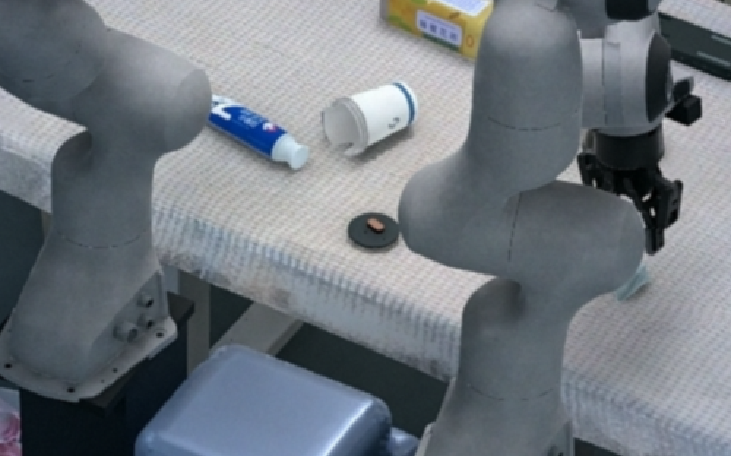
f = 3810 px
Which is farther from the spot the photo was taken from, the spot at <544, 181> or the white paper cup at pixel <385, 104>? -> The white paper cup at pixel <385, 104>
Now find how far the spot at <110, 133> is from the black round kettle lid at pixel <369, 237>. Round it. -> ~0.5 metres
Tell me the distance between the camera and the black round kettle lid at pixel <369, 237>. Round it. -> ~4.4 metres
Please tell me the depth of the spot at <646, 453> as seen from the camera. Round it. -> ~4.2 metres
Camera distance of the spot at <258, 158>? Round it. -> ~4.5 metres
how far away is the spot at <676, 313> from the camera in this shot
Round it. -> ~4.3 metres
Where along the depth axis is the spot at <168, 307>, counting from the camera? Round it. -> ~4.3 metres
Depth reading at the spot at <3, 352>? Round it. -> ~4.2 metres
